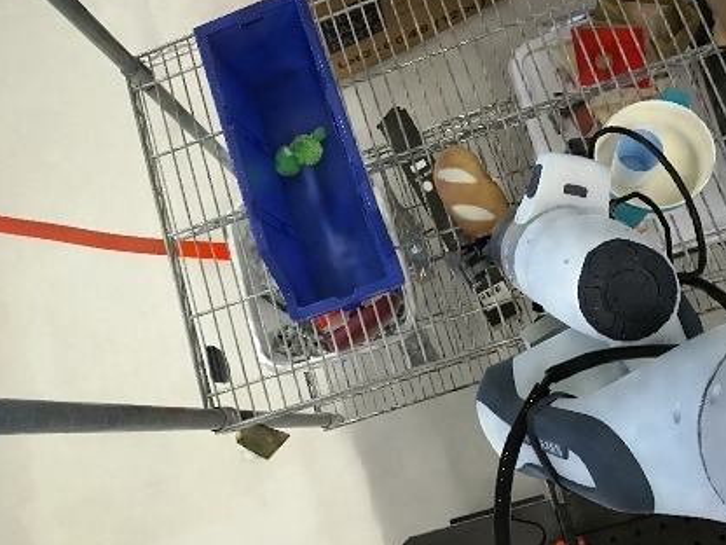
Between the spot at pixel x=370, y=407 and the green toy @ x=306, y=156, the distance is 31.7 inches.
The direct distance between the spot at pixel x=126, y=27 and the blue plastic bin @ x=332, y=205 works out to 49.0 inches.
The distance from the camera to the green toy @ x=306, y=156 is 36.1 inches.
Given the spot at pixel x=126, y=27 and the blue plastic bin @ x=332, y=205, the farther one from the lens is the spot at pixel x=126, y=27.
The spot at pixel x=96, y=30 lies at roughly 35.9 inches from the camera.
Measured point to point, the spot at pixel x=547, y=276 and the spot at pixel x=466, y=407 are 41.1 inches apart.
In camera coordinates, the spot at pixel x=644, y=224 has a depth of 47.8 inches.
